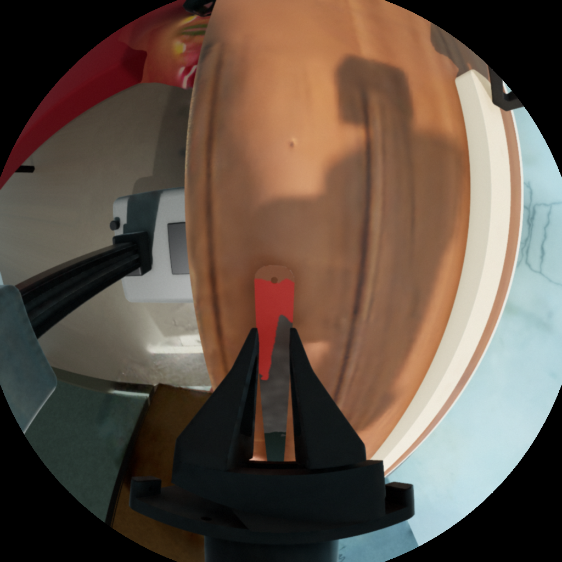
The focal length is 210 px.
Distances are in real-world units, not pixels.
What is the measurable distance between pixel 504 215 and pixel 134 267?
2.731ft

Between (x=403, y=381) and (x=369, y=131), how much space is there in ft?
0.672

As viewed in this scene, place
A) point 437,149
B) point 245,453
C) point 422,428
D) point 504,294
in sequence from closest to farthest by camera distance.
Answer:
point 245,453, point 437,149, point 504,294, point 422,428

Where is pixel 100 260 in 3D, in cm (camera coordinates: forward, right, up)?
(39.9, -47.9, 5.5)

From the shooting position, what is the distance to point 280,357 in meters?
0.126

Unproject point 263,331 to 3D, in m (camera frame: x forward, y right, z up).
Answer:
(0.119, -0.011, -0.030)

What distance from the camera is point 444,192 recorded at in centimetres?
10.1

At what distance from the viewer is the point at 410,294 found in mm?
125

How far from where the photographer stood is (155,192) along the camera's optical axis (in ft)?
2.077

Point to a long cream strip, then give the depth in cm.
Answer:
[495, 200], 7.9 cm

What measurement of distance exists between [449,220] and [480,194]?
36 mm

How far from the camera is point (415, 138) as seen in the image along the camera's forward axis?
9.0 cm

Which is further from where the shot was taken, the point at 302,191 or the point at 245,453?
the point at 302,191

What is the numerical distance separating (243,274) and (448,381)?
203 millimetres

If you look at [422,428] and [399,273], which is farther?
[422,428]

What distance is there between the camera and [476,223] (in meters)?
0.099

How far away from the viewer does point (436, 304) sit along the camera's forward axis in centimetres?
12.9

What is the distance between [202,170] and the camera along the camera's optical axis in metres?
0.099
